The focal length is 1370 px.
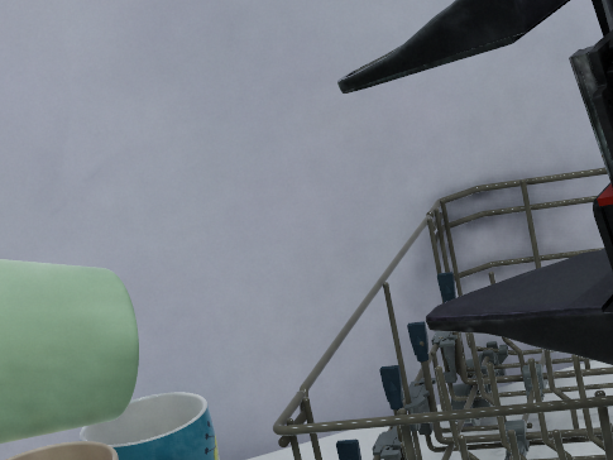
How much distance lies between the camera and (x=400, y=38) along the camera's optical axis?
101.5 centimetres

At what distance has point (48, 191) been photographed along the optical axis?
98.0 cm

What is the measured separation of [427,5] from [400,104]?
0.07 metres

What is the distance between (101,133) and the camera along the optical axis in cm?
98.0

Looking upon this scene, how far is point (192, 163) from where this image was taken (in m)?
1.00

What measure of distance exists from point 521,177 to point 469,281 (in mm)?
89

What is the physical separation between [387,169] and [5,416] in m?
0.58

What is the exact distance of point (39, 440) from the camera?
1.01 m

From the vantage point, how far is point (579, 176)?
102.2cm

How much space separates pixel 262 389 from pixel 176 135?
20.6 centimetres

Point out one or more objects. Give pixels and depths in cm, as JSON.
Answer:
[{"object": "wire dish rack", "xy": [489, 372], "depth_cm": 77.4}]

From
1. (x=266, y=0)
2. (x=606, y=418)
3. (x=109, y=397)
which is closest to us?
(x=109, y=397)

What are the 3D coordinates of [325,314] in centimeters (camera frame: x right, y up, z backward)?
(1.4, -6.4, -104.2)

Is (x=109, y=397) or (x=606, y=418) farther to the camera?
(x=606, y=418)

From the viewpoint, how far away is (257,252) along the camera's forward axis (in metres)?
1.02

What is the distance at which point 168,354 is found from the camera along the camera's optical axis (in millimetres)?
1021

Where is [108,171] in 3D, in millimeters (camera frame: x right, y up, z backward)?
(-144, 43, -986)

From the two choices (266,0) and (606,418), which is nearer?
(606,418)
